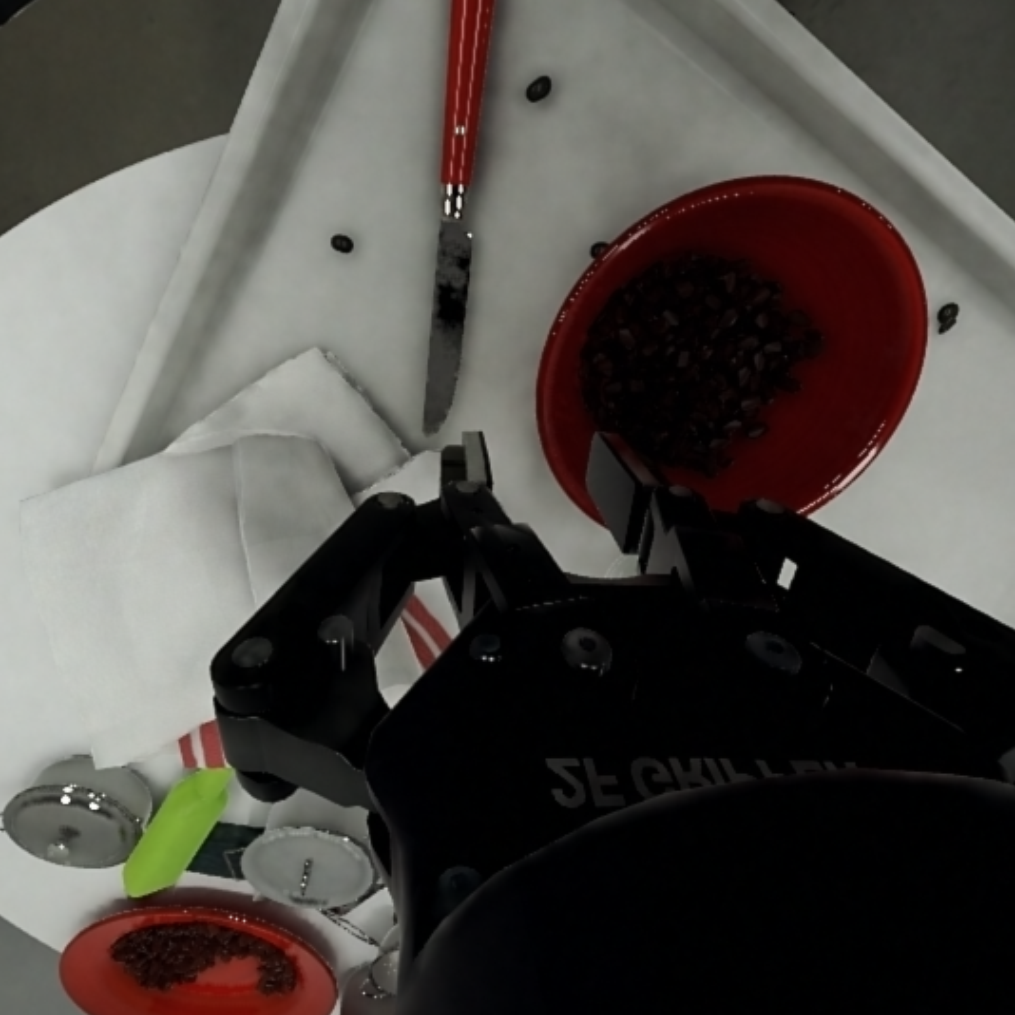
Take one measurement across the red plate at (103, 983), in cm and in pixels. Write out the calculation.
Actual size ≈ 25.7 cm
Opposite edges: (58, 974), (334, 974)
Size in pixels = 334 − 58 = 276 px
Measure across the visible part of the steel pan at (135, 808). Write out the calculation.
Actual size ≈ 8.6 cm
Opposite edges: (43, 768), (150, 815)
Size in pixels = √((150 − 43)² + (815 − 768)²) = 117 px
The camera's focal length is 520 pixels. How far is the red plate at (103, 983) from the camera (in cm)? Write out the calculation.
Distance = focal length × actual size / size in pixels = 520 × 25.7 / 276 = 48.4 cm
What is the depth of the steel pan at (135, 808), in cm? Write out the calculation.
Distance = focal length × actual size / size in pixels = 520 × 8.6 / 117 = 38.2 cm
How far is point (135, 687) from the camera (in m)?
0.274
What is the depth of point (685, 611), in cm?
9.0
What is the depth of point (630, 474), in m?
0.136
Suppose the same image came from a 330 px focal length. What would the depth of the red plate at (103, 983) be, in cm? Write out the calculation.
Distance = focal length × actual size / size in pixels = 330 × 25.7 / 276 = 30.7 cm
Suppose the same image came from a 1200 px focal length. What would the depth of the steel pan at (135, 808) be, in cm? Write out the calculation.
Distance = focal length × actual size / size in pixels = 1200 × 8.6 / 117 = 88.2 cm
